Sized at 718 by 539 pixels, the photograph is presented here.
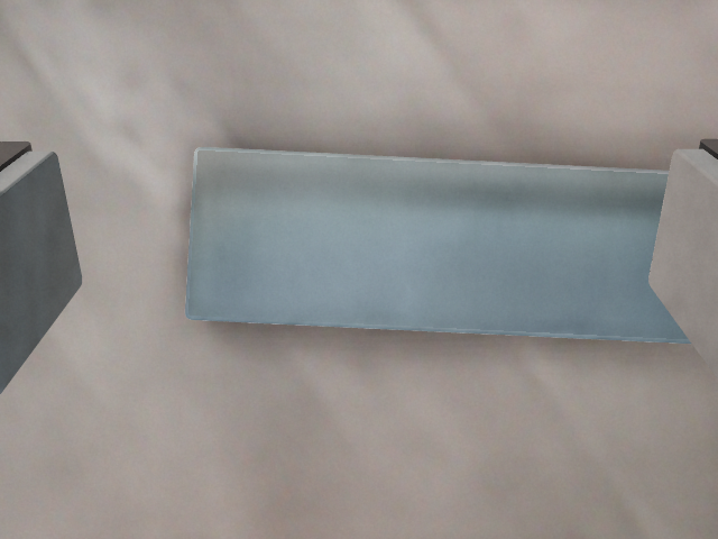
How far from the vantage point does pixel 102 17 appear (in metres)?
0.146

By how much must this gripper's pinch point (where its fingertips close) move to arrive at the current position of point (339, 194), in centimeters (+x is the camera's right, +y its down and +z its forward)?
(-0.4, -0.7, 4.4)

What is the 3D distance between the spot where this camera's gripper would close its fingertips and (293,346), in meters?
0.060

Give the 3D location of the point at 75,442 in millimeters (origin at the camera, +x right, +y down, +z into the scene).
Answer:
(-54, 33, 140)

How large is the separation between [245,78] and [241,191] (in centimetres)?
2.8

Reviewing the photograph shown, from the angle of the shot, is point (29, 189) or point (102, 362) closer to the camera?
point (29, 189)

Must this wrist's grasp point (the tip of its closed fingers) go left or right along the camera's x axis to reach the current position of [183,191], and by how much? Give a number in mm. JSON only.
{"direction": "left", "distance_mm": 35}

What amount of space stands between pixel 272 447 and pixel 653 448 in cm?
7.4

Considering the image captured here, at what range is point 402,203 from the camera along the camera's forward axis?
0.430 ft

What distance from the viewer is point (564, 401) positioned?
0.466 ft

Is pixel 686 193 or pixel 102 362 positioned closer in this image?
pixel 686 193

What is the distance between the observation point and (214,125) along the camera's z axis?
0.145 meters

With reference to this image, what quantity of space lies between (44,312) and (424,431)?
0.267 ft

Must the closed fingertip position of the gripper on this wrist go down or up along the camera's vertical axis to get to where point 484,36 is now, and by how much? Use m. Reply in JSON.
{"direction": "up", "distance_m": 0.041}

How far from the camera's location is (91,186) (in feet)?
0.471

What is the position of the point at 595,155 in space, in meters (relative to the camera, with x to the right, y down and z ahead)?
(0.047, -0.023, 0.145)

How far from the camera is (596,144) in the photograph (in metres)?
0.146

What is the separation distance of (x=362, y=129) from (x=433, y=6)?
0.029 meters

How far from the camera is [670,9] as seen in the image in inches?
5.81

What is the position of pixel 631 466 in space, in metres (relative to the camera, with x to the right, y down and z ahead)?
(0.053, 0.038, 0.142)

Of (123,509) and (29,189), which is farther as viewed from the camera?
(123,509)

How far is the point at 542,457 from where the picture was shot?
0.141 m

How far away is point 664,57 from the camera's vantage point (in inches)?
5.78

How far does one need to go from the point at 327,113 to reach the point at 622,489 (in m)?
0.093
